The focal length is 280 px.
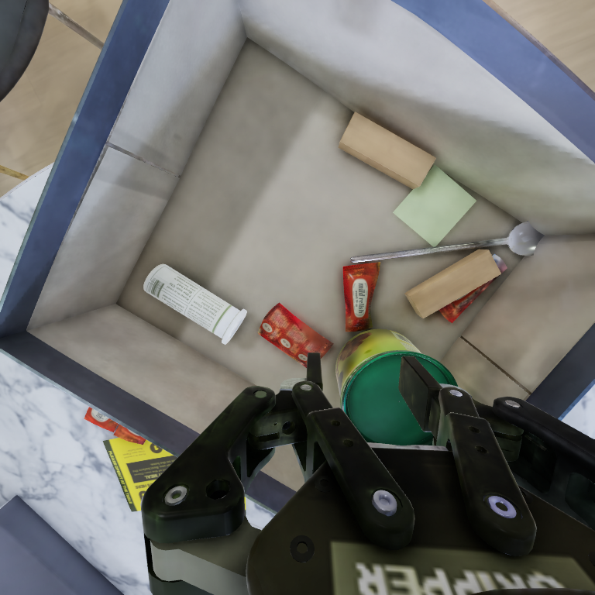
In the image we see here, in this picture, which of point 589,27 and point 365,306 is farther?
point 589,27

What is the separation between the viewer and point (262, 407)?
0.10 meters

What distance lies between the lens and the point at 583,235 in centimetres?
21.2

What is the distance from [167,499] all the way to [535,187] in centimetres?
27.0

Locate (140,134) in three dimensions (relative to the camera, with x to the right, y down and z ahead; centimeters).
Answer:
(-10.2, -10.6, 18.4)

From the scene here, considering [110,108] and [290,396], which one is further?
[110,108]

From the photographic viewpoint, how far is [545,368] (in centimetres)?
18.3

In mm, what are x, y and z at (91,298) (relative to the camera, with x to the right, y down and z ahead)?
(-174, 1, 239)

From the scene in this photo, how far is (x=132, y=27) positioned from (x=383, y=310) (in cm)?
25.6

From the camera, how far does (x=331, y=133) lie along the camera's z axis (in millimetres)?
242

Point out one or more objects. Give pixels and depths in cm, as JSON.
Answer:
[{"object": "green sticky note", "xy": [441, 198], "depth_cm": 24.7}, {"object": "silver utensil", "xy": [517, 239], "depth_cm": 25.1}, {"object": "building block", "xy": [439, 294], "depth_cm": 25.0}, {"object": "wooden block", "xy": [413, 170], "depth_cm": 23.1}, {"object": "red sachet", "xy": [363, 285], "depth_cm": 25.7}, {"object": "small white tube", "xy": [159, 281], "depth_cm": 24.5}]

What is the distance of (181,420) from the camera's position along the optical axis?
7.98 inches

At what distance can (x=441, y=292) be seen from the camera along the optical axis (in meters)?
0.25

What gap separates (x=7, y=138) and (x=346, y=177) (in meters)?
1.31

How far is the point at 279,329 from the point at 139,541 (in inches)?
12.84

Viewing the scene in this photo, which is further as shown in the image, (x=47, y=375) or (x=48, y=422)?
(x=48, y=422)

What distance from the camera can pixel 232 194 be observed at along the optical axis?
256mm

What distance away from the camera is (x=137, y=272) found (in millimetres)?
275
